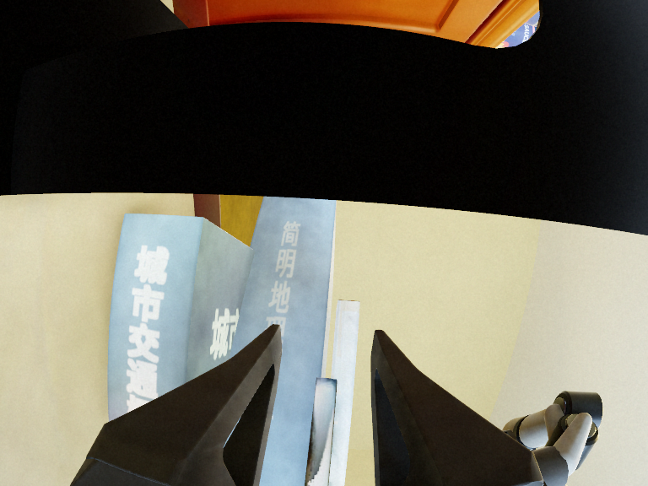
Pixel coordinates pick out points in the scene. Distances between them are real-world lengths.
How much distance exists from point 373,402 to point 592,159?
0.097 meters

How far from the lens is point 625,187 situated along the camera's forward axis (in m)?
0.052

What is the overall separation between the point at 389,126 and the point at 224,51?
0.033 metres

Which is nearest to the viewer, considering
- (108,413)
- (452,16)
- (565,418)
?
(108,413)

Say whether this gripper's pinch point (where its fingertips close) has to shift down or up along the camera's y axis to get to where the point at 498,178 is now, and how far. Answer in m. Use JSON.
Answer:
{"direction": "up", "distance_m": 0.048}

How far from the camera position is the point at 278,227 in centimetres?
17.8

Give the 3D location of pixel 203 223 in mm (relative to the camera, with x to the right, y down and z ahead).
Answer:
(-42, -7, 107)

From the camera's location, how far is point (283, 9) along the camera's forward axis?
0.351m

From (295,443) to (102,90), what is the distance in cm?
13.3

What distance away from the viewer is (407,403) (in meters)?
0.061

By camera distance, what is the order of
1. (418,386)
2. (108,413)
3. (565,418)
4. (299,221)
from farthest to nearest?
(565,418)
(299,221)
(108,413)
(418,386)

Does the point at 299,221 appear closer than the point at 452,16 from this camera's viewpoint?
Yes

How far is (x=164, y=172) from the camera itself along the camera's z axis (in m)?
0.052

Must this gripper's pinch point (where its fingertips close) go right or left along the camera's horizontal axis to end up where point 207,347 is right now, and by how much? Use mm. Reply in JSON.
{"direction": "left", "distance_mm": 46}

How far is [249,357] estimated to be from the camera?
82 mm

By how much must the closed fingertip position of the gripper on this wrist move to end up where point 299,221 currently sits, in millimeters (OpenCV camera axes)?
(-15, -48, 65)

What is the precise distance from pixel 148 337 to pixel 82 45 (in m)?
0.101

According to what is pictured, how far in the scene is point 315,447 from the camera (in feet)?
0.339

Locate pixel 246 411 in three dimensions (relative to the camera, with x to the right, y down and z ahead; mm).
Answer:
(-25, 55, 92)

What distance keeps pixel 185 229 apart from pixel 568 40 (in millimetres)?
127

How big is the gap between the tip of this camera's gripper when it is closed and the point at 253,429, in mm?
42

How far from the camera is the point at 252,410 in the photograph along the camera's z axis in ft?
0.304

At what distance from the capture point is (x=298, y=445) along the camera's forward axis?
11.2cm

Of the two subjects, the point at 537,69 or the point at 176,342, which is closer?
the point at 537,69

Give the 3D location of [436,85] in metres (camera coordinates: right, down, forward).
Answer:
(0.020, -0.028, 0.050)

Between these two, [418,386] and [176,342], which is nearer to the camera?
[418,386]

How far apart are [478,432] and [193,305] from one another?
9.3 centimetres
